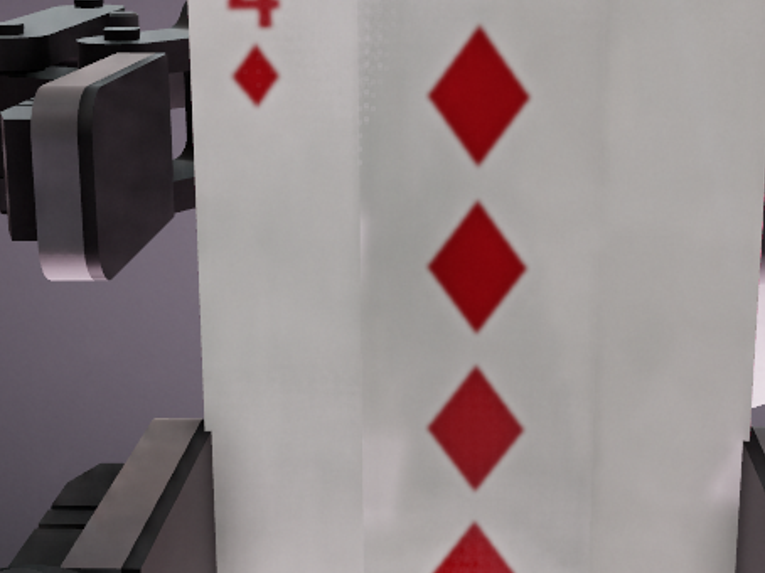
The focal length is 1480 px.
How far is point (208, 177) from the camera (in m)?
0.143
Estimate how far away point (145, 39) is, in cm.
20.2
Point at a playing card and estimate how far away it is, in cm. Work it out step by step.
Location: (492, 110)
Edge pixels: (198, 264), (759, 264)
Apparent span = 759 − 198 = 561 px
Physical span ≈ 5.5 cm
Depth = focal length × physical span / apparent span = 1480 × 5.5 / 561 = 14.5 cm
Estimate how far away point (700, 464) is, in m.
0.151
